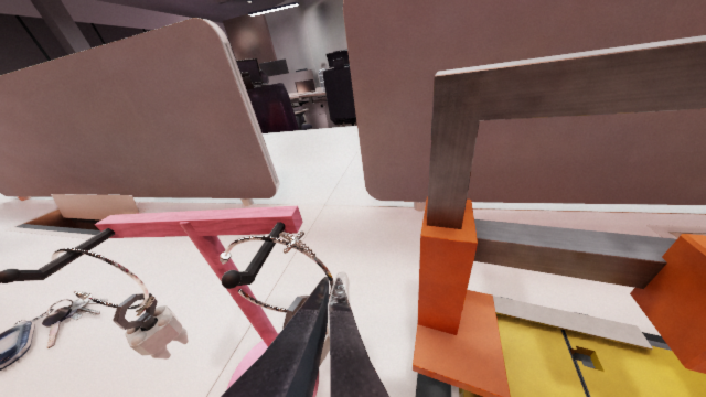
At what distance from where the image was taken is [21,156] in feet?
2.049

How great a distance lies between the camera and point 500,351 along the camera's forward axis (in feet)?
0.406

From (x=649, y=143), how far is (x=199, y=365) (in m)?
0.593

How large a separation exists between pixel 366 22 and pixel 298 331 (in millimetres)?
335

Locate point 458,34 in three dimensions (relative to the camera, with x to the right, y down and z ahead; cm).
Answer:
(12.7, -19.7, 25.5)

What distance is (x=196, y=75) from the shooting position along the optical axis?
364 mm

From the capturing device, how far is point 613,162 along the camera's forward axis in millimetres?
288

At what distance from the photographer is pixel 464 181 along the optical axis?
8.8 centimetres

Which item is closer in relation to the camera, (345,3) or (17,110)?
(345,3)

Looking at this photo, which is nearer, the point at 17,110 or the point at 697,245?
the point at 697,245

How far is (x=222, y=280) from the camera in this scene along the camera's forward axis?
7.5 cm

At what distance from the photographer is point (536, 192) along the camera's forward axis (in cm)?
33.3

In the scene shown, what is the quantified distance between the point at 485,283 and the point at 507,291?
22mm

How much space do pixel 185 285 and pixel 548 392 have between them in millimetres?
423

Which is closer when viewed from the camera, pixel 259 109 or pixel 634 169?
pixel 634 169

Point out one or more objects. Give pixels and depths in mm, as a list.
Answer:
- toy printer (658, 68): 55 mm
- open jewellery ring (296, 240): 86 mm
- cable hatch lid (97, 210): 611 mm
- earring stand (236, 223): 117 mm

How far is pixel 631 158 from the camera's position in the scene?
281 millimetres

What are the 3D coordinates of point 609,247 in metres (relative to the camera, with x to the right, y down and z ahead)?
(0.107, 0.020, 0.089)
